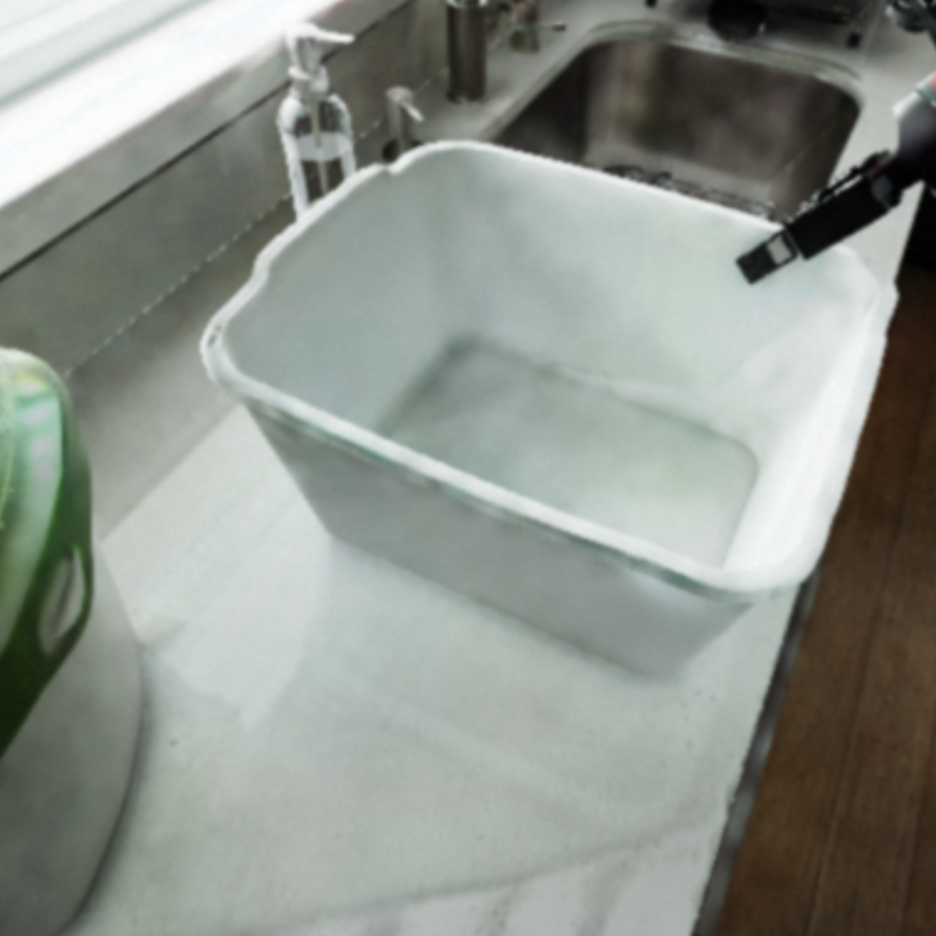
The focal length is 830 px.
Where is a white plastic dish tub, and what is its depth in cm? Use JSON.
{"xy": [670, 423], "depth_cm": 69.3}
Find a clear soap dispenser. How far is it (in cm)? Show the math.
Pixel: (309, 109)
Endpoints: (279, 120), (350, 118)
Size in pixels = sqrt((350 - 279)^2 + (120 - 118)^2) = 71 px
Actual size: about 6.6 cm
Distance = focal length * actual size / size in pixels = 830 * 6.6 / 71 = 77.2 cm
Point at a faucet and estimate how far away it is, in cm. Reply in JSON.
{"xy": [468, 33], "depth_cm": 98.1}
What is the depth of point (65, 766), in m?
0.394
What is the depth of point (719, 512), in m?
0.634
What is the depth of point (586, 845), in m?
0.478
